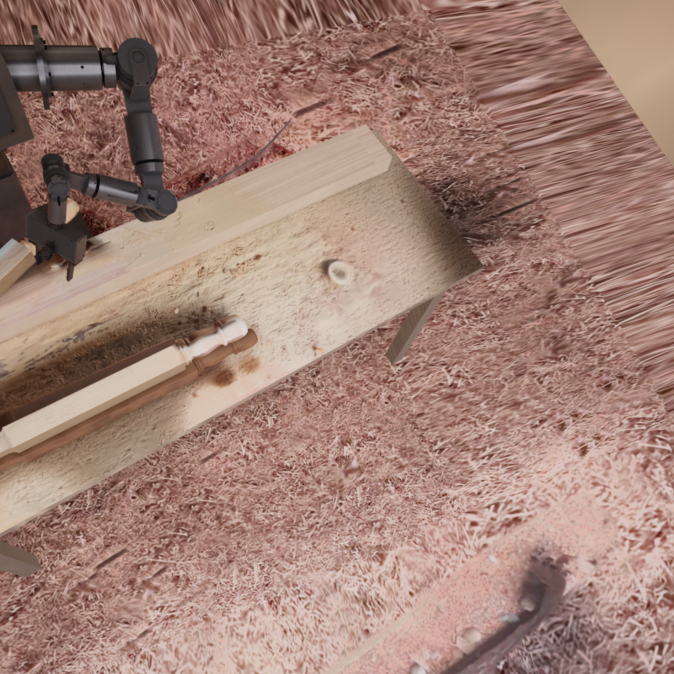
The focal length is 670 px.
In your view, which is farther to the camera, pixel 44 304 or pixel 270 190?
pixel 270 190

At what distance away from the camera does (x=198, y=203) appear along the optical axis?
2276 millimetres

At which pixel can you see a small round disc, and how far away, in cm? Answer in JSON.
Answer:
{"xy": [326, 271], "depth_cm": 233.3}

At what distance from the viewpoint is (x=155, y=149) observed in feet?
6.492

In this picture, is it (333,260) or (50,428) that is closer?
(50,428)

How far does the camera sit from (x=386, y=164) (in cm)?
251.1

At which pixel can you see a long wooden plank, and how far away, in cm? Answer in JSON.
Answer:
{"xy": [280, 197], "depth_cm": 233.6}

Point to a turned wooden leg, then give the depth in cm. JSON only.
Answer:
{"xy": [246, 343], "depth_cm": 212.1}

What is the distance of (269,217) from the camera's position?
234.4 cm

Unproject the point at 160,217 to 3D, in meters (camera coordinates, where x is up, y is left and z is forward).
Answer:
(0.361, 0.535, 2.009)

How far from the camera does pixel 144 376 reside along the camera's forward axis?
193.7 centimetres

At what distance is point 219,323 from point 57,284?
0.522 meters

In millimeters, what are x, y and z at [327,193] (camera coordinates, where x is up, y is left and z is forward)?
(527, 35, 2439)

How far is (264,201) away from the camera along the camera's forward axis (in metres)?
2.320

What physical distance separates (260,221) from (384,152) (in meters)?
0.551

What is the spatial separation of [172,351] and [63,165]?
1.950 ft

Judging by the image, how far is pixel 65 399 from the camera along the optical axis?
1.875 meters

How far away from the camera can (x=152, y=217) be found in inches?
79.07

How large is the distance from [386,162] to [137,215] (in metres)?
0.953

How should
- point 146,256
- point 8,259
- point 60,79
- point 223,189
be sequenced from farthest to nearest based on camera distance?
point 223,189
point 146,256
point 8,259
point 60,79
